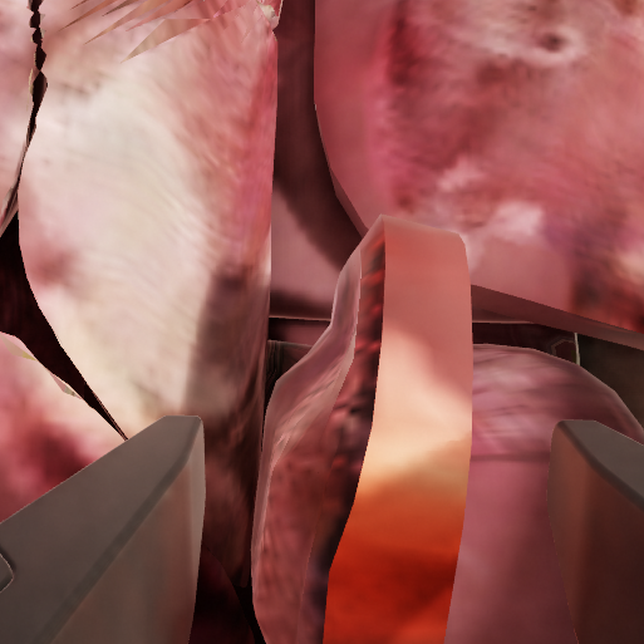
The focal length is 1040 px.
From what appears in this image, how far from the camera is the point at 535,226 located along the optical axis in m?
0.17

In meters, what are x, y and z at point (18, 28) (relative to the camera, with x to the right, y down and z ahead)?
(-0.041, -0.039, 0.136)

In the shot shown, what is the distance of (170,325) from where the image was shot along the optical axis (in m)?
0.14

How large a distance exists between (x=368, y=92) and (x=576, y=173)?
0.123 ft

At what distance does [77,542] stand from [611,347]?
14.4cm

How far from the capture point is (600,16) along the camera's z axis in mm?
177

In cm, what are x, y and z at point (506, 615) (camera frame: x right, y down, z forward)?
(2.7, 4.4, 16.0)

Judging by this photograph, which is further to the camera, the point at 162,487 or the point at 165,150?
the point at 165,150

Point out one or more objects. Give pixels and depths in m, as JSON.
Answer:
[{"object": "raw meat slice", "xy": [392, 433], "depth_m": 0.113}]

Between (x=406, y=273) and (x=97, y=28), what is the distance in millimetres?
57

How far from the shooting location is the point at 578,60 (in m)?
0.17

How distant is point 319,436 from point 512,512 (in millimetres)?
58

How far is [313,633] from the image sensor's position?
0.11 meters

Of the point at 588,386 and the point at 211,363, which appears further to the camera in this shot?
the point at 588,386

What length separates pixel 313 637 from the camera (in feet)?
0.37

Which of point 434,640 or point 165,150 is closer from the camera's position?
point 434,640

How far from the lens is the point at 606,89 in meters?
0.17

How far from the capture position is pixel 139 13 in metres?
0.15
